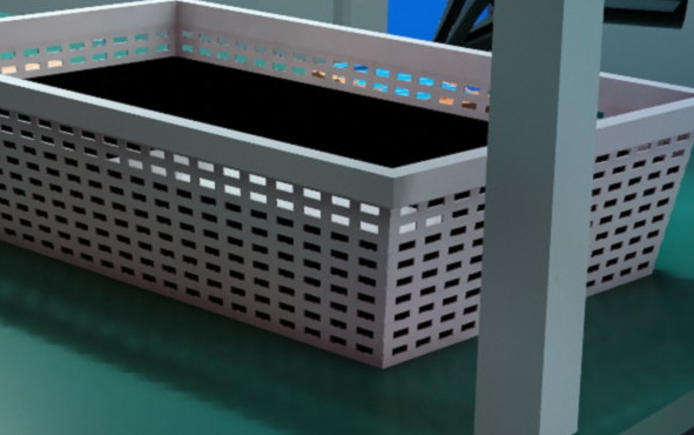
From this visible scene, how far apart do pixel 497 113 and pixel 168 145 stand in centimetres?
19.9

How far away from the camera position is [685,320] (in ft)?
2.873

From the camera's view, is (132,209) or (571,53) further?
(132,209)

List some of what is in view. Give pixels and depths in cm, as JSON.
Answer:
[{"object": "perforated basket", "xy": [348, 166], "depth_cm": 75.6}]

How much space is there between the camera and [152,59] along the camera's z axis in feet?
3.844

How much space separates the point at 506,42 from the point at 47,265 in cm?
34.3

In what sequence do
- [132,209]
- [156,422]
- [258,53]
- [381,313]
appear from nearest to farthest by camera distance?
[156,422]
[381,313]
[132,209]
[258,53]

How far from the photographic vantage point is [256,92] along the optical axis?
113.6 cm

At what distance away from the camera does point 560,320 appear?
0.706m

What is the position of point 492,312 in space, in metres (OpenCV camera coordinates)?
(0.057, 0.037, 0.711)

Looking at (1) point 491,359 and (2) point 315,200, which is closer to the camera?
(1) point 491,359

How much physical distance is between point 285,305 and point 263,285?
0.015 metres

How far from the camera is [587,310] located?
2.906 ft

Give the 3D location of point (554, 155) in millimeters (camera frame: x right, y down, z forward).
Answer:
(77, -23, 680)

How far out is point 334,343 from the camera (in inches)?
32.10

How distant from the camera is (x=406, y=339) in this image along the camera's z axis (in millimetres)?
804

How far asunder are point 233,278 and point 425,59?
9.79 inches

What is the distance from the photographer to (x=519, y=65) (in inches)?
26.82
